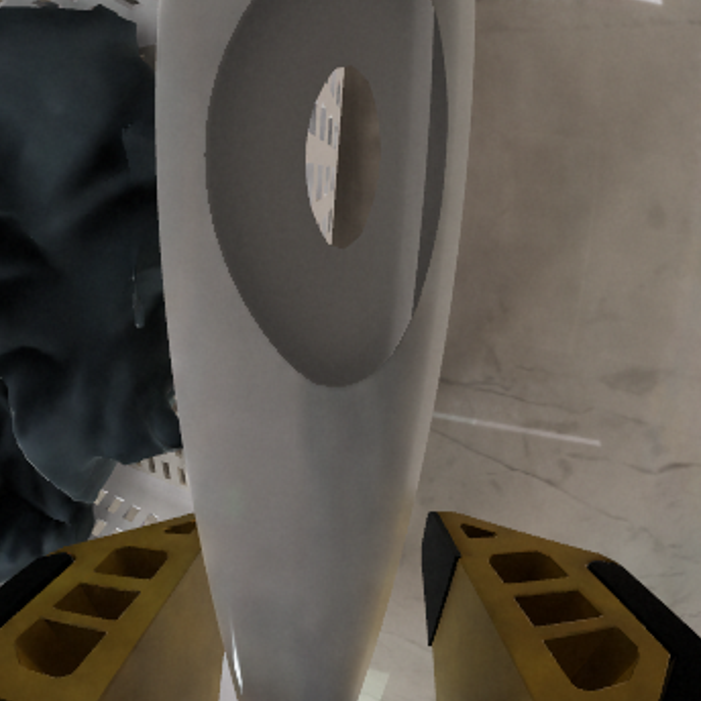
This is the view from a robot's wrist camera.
Check which of point (371, 276) and point (54, 159) is farther from the camera. Reply in plain English.
Of point (371, 276) and point (54, 159), the one sitting further away is point (54, 159).
From this vantage point, how far off is point (569, 441)? (in mm) Reply in plain English.
Seen from the camera, point (569, 441) lies at a depth of 125 millimetres.
Point (113, 151) closer than 80 millimetres to the lens?
no
Tell me the distance between the camera and point (143, 453). (in mm) Reply in plain English.
From where the picture was taken, point (143, 453) is about 132 millimetres away.
